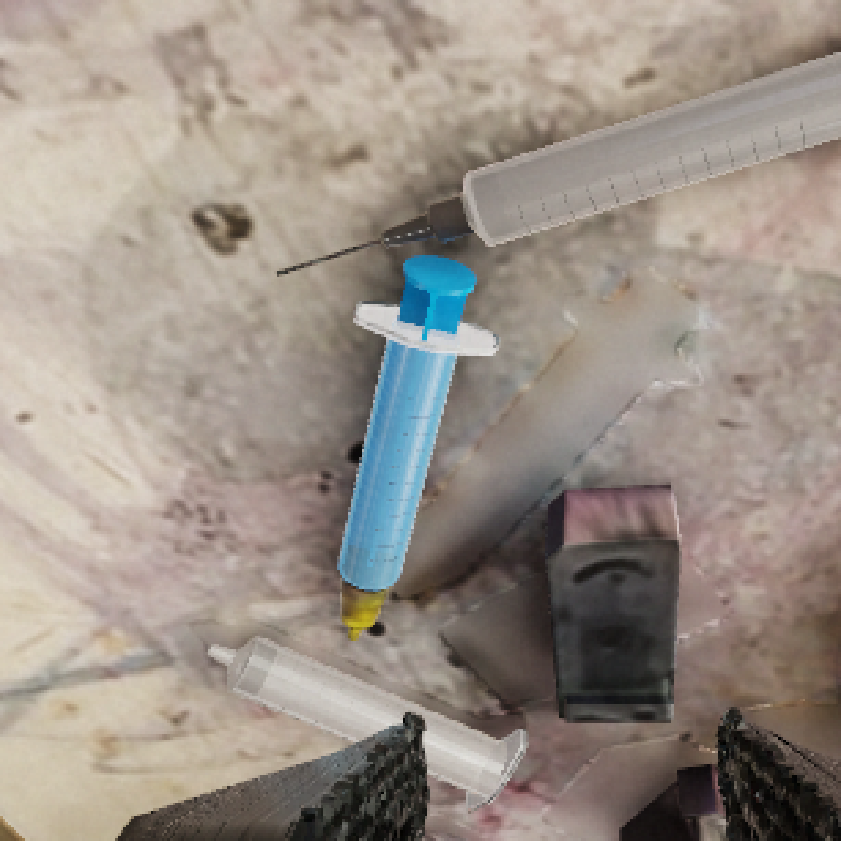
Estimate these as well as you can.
Question: What's the forward offset of the black cartridge at column 606, row 678 from the fingertips along the tool axis, in cm? Digits only.
Answer: 6.4

Question: Distance from the jaw tips to the spot at column 513, row 56 along the approach axis, in cm? Digits only.
Answer: 3.6

Question: How far does the TCP still need to travel forward to reach the level of the blue syringe at column 371, row 543, in cm? Digits only.
Answer: 5.7

Question: how far is the spot at column 343, row 78 in front of gripper along the direction its pointing
In cm, please. Digits only.
Answer: 3.7

Question: left or right to line up w/ the blue syringe at column 371, row 543?
Answer: left

Question: In end-effector terms, how much left/right and up/down until the tool tip points at the spot at column 343, row 78, in cm?
Answer: left 4.4; up 11.9

Question: Please report the left/right offset of the black cartridge at column 606, row 678 from the gripper. In cm, please.
Answer: right 0.8

